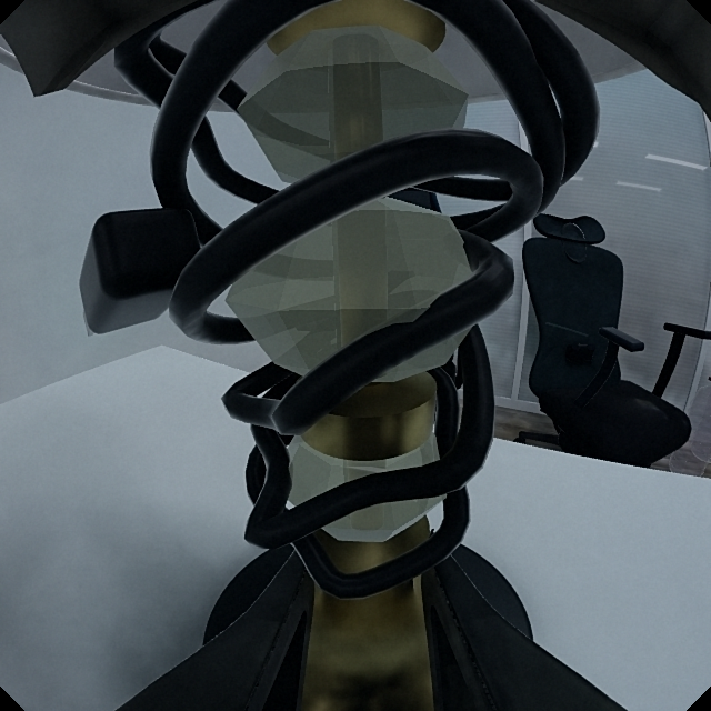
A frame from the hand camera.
Query: Camera-to-office chair at pixel (624,414) range? In metres, please. A rough figure will do.
Result: 0.88 metres
Query: Camera-to-point at (82,577) range? In metres, please. A rough figure will do.
Result: 0.12 metres
Query: Camera-to-point at (527,627) range? In metres, please. A rough figure will do.
Result: 0.09 metres
Query: Camera-to-point at (547,401) range? In metres, please. A rough figure will do.
Result: 1.07 metres
Query: Camera-to-point at (568,612) range? In metres, please. A rough figure will do.
Result: 0.10 metres
Query: Camera-to-point at (97,403) range? In metres, please. A rough figure will do.
Result: 0.33 metres
Query: Find the distance between the point at (527,627) and the office chair at pixel (624,414). In metres, please. A rough figure will do.
Result: 1.17 metres
Query: What's the depth of the point at (171,420) in this frame? In metres, please. A rough figure will do.
Result: 0.30 metres
